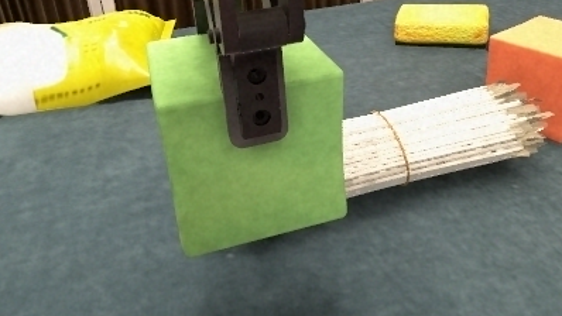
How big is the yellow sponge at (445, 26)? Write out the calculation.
True size ≈ 9.8 cm
Endpoints: (395, 26), (488, 26)
Size in pixels = 488 − 395 = 93 px
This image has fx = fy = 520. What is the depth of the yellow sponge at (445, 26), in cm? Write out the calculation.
Depth = focal length × true size / size in pixels = 520 × 9.8 / 93 = 54.8 cm
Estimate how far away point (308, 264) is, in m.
0.30
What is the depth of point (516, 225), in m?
0.32
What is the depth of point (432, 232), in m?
0.32
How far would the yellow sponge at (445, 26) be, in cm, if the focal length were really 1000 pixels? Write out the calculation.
Depth = focal length × true size / size in pixels = 1000 × 9.8 / 93 = 105.4 cm
